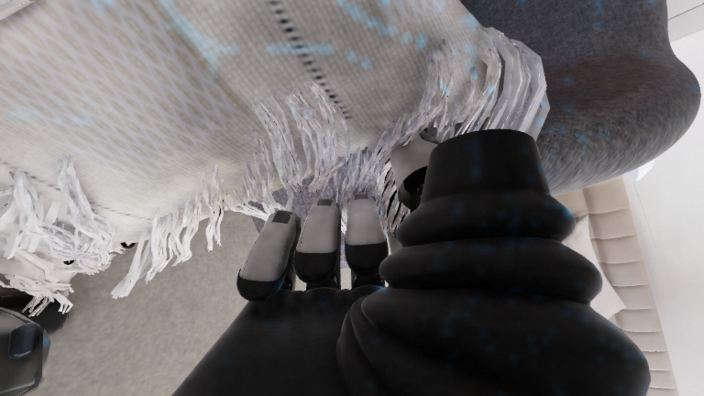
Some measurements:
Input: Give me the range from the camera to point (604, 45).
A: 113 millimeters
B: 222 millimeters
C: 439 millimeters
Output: C
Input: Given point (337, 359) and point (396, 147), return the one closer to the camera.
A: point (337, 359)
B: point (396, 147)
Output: A
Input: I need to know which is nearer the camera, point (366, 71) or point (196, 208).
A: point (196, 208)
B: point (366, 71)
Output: B
